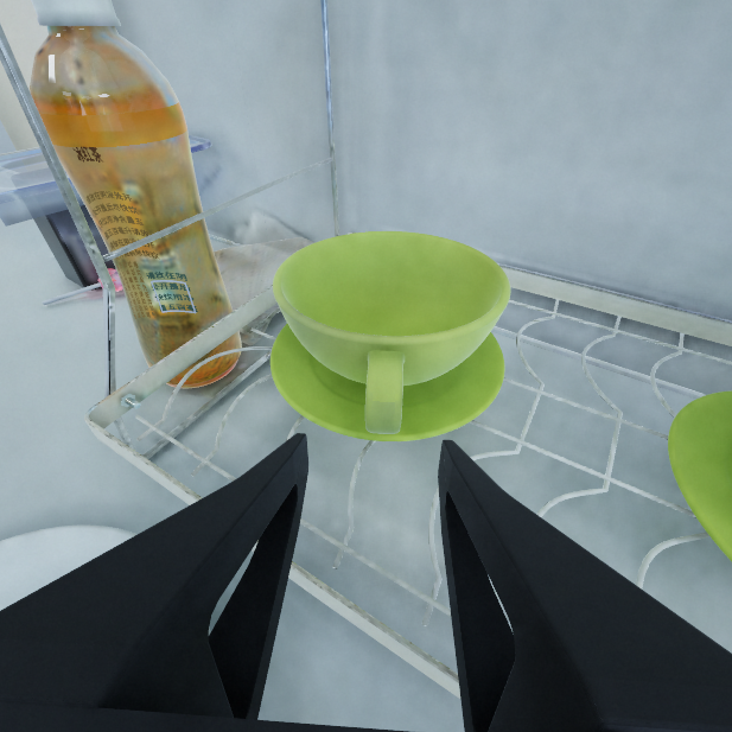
[request] Out of point (x=449, y=516) and the green cup located at (x=398, y=317), which is closer in?
[reply] Point (x=449, y=516) is in front.
[request] Would you say point (x=352, y=342) lies more than 20 cm from where the camera is?
[reply] nope
[request] Depth reading at point (x=62, y=70)?
[reply] I'd estimate 16.3 cm.
